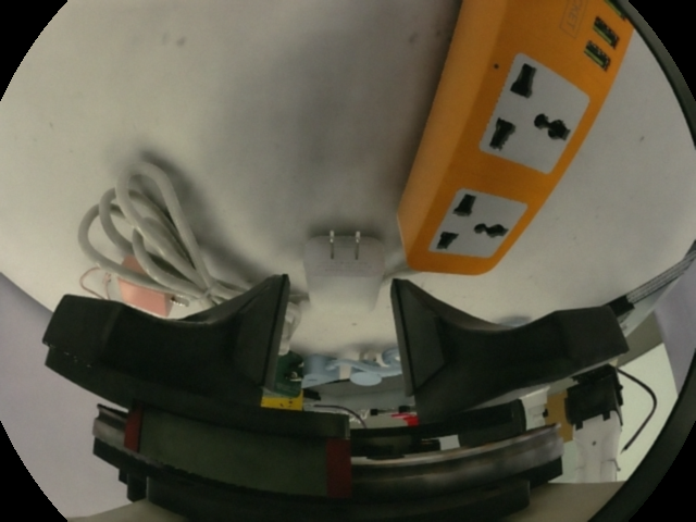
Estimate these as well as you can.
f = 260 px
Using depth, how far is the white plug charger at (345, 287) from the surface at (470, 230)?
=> roughly 0.070 m
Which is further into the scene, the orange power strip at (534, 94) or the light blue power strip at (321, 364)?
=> the light blue power strip
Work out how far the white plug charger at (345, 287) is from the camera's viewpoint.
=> roughly 0.139 m
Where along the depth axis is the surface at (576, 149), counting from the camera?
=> roughly 0.064 m
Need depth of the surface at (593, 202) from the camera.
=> roughly 0.117 m
